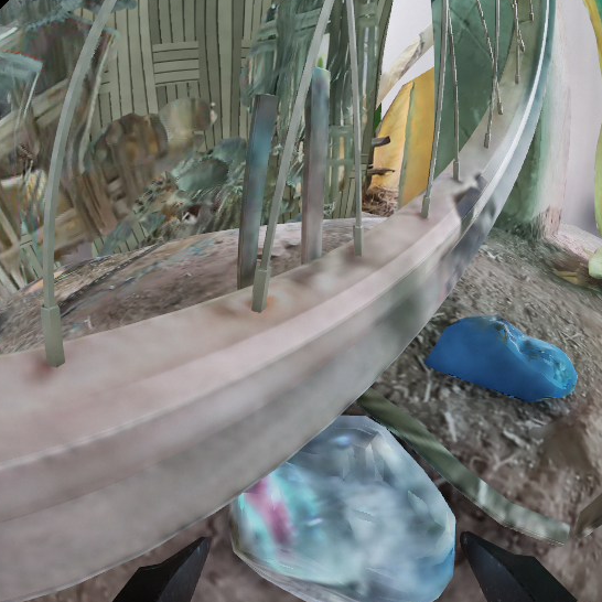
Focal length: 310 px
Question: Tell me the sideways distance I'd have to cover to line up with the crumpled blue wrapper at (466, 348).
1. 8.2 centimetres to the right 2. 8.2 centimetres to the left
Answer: 1

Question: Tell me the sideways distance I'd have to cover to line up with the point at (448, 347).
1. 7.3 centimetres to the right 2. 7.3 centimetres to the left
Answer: 1

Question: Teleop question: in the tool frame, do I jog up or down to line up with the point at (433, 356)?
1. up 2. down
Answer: 1

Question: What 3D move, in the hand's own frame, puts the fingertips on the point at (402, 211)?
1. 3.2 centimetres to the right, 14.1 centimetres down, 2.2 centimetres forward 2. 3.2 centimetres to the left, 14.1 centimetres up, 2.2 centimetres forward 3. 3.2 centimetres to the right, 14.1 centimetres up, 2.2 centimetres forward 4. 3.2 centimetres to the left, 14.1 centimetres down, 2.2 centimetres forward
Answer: 3

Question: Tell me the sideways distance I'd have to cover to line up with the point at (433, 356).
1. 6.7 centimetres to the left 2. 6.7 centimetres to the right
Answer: 2

